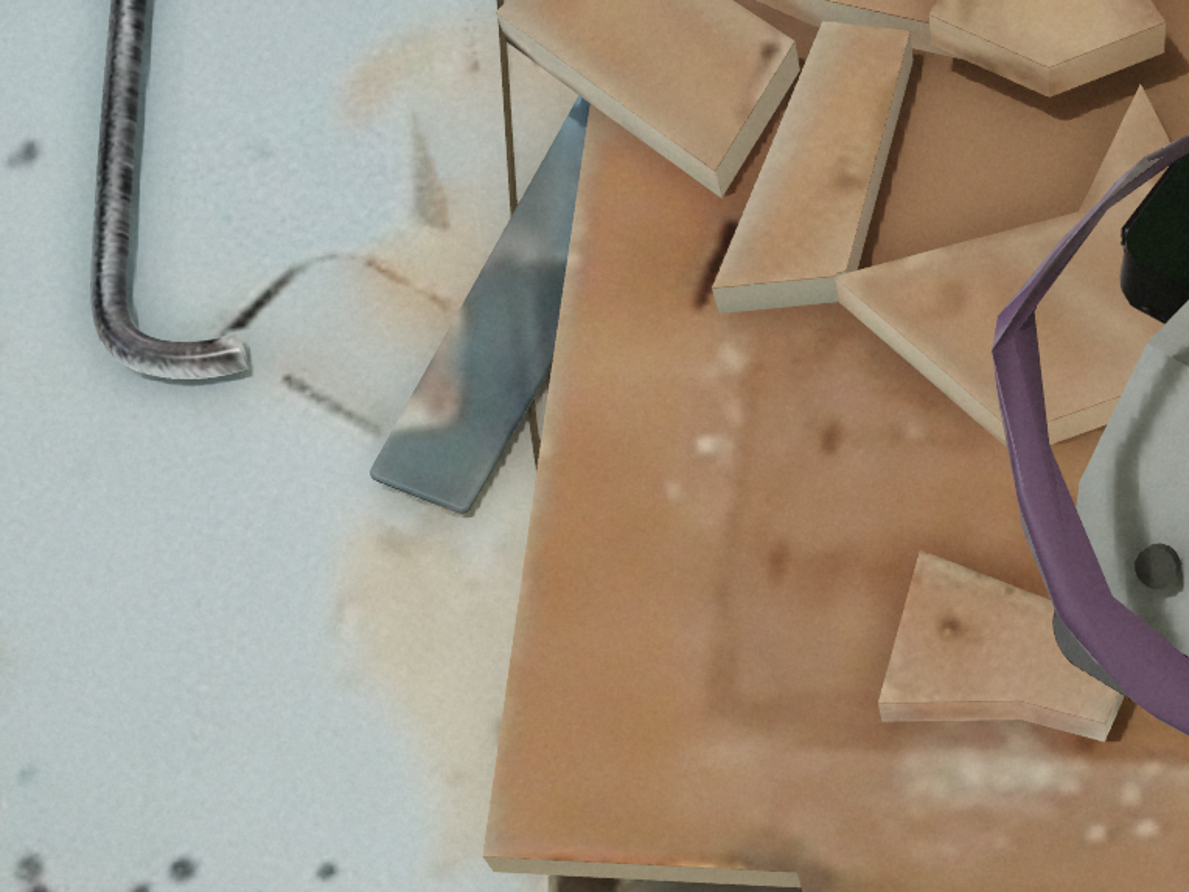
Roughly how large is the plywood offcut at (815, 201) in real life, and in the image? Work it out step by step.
True size ≈ 5.9 cm
Edges: (772, 307), (888, 28)
Apparent size = sqrt((888 - 772)^2 + (307 - 28)^2) = 302 px
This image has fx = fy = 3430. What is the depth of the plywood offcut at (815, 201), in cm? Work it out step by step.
Depth = focal length * true size / apparent size = 3430 * 5.9 / 302 = 67.0 cm
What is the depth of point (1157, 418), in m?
0.435
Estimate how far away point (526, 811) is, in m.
0.630
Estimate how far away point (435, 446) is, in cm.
70.0
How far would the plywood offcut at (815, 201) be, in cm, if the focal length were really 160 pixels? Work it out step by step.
Depth = focal length * true size / apparent size = 160 * 5.9 / 302 = 3.1 cm
